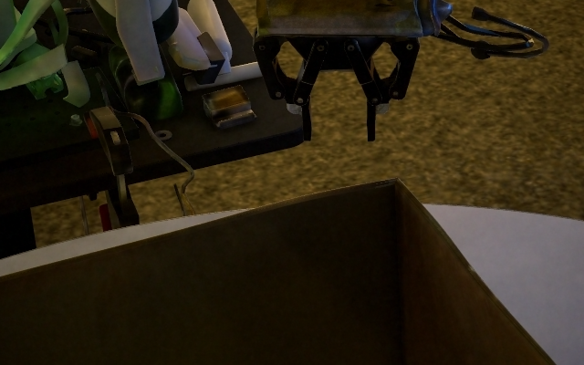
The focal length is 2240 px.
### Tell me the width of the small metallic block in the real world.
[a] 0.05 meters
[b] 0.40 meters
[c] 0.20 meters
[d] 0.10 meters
a

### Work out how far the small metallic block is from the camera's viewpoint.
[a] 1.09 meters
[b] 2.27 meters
b

